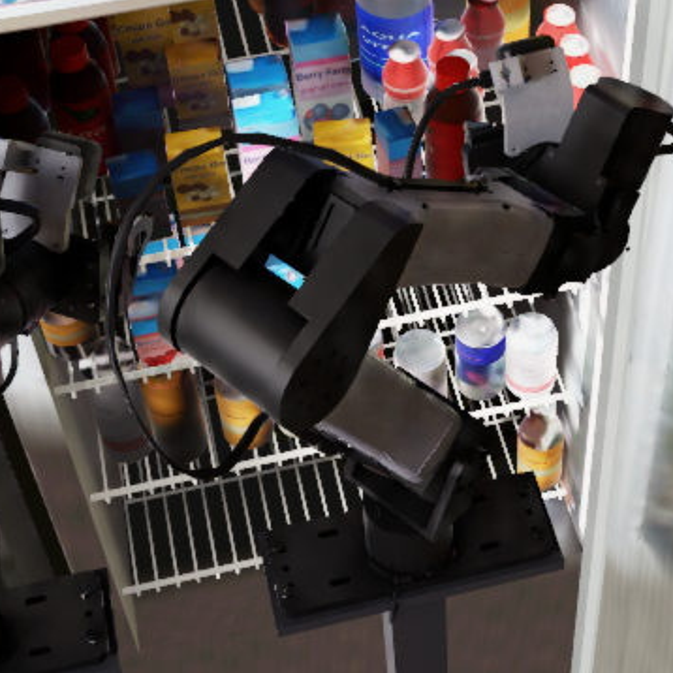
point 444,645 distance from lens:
48.8 in
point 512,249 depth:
37.4 in
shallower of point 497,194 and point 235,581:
point 497,194
